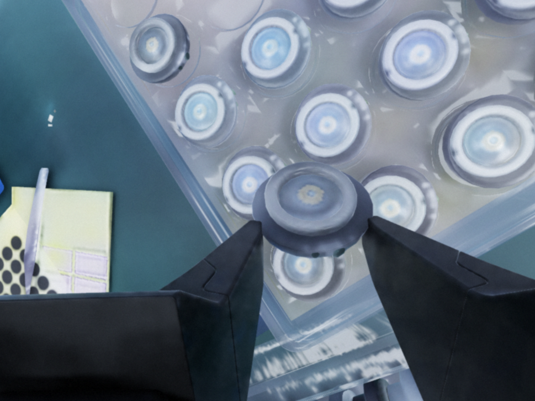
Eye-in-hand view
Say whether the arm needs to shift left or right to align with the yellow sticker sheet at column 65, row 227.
Left

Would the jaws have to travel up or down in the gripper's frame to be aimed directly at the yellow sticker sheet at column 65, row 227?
Down

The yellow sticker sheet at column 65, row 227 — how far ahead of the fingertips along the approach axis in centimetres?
About 13.3 cm

